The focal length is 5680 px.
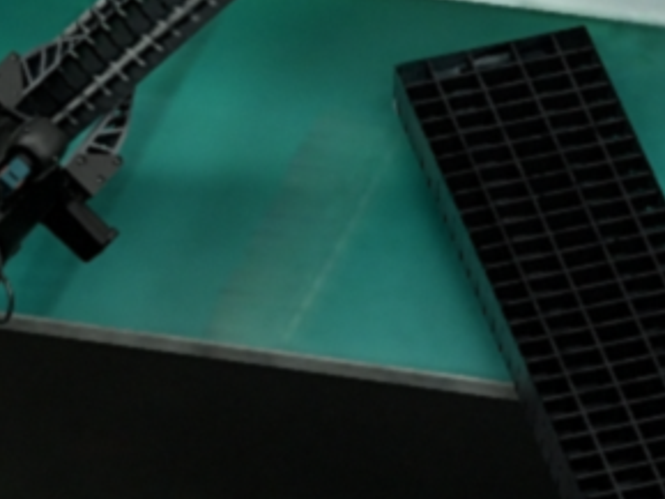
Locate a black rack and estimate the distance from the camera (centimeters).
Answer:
[656, 401], 333.6 centimeters

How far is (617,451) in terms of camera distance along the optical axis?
3.31 metres

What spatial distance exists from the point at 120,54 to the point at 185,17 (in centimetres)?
5.4

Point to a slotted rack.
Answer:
[120,63]

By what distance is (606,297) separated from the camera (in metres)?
3.41

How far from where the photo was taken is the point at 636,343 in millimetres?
3365

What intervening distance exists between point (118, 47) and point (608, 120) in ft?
1.25

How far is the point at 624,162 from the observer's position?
3.45m

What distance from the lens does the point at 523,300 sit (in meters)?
3.38

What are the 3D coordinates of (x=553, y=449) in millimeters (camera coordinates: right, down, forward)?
(129, 117, 3326)

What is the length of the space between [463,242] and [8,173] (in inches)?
15.59

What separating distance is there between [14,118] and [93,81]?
6.3 centimetres

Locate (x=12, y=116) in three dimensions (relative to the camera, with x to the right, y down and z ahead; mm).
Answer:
(-181, -75, 3204)

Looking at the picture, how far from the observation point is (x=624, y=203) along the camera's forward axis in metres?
3.44

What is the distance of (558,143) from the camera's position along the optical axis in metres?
3.46

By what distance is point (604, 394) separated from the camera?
3342 millimetres
